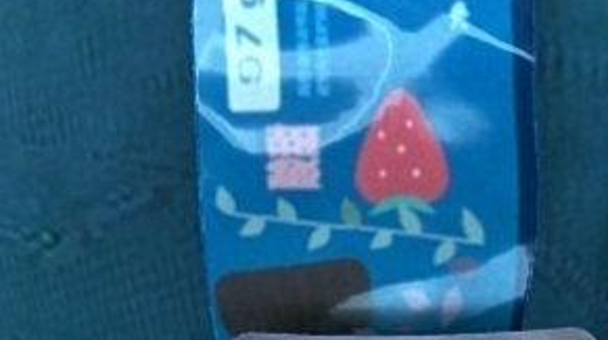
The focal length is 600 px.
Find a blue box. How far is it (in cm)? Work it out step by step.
Location: (335, 144)
Edges: (196, 123), (534, 117)
Span in the image = sqrt((534 - 196)**2 + (123 - 117)**2) = 338 px
Actual span ~ 5.3 cm
Distance from the camera = focal length * actual span / span in the image = 600 * 5.3 / 338 = 9.4 cm
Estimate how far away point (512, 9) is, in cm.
9.2
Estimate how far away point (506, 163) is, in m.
0.09
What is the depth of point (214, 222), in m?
0.09
